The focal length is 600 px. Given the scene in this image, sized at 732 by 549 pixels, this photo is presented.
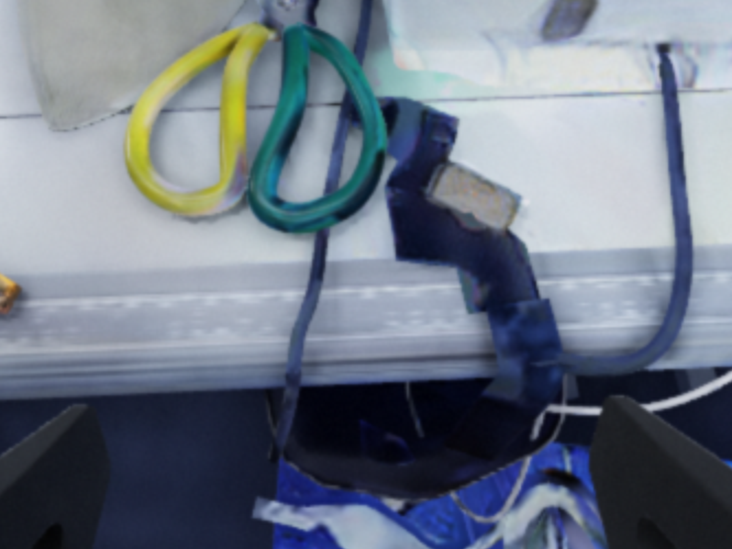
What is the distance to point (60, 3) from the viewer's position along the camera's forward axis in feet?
0.963

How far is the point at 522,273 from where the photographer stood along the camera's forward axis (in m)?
0.257

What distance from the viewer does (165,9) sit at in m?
0.293

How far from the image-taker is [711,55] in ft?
0.963

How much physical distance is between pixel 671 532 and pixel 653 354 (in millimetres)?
193

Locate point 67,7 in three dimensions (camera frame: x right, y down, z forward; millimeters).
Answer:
(-155, -139, 293)

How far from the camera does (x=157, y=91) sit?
0.272 metres

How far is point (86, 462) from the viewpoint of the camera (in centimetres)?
8.4

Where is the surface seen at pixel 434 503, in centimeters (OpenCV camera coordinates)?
(4.9, 16.4, 45.2)

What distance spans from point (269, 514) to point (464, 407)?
0.158 meters

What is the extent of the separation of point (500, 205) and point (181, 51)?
17.4 centimetres

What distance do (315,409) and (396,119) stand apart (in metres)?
0.223

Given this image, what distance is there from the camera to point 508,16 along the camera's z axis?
275mm

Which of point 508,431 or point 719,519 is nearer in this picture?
point 719,519

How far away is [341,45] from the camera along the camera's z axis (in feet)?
0.927
